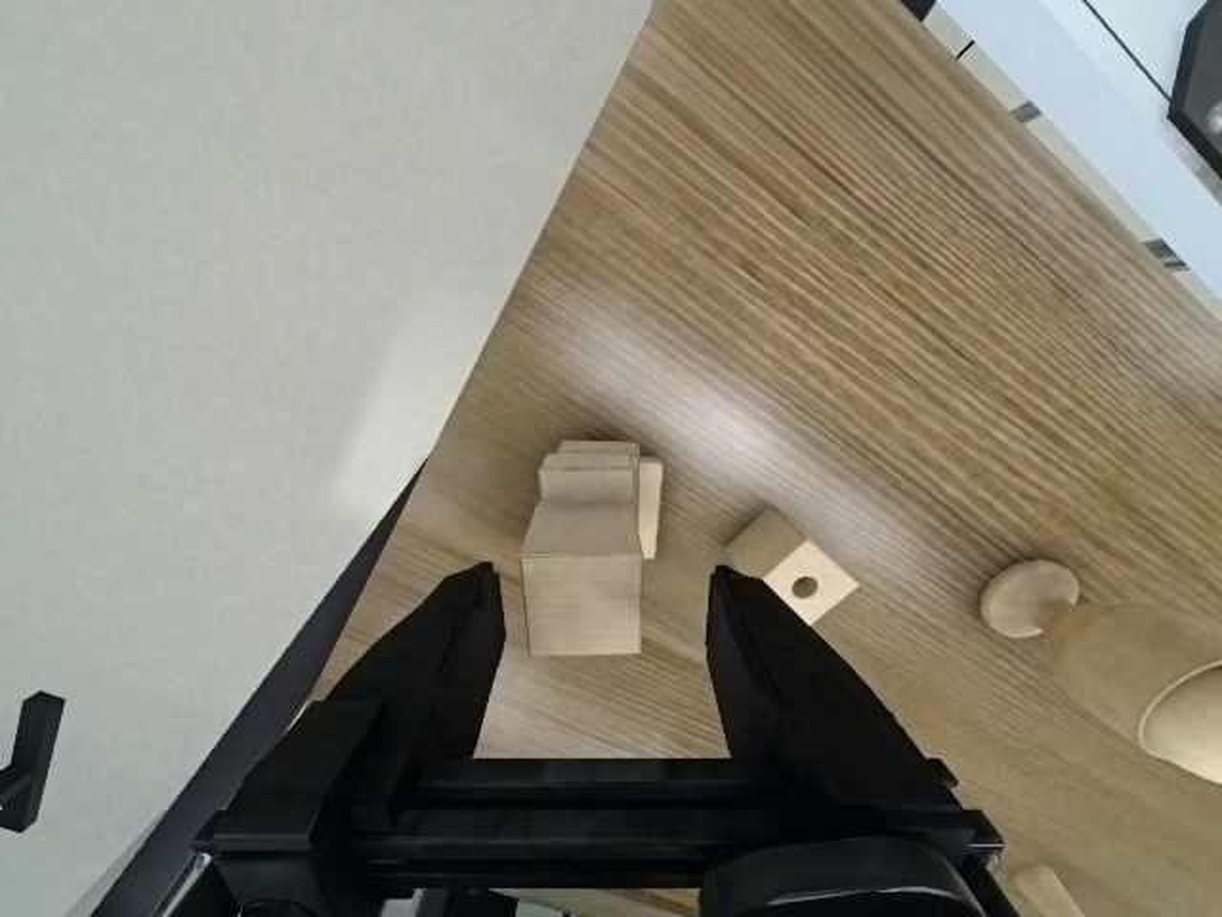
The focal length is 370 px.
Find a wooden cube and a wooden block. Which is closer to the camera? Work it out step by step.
Wooden cube: at (573, 549), depth: about 8.7 cm
Wooden block: at (600, 472), depth: about 11.0 cm
Depths: 8.7 < 11.0
Answer: wooden cube
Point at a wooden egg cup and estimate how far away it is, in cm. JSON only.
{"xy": [1133, 652], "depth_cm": 12.6}
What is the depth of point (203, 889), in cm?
4.2
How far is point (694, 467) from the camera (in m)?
0.153
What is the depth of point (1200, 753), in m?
0.112
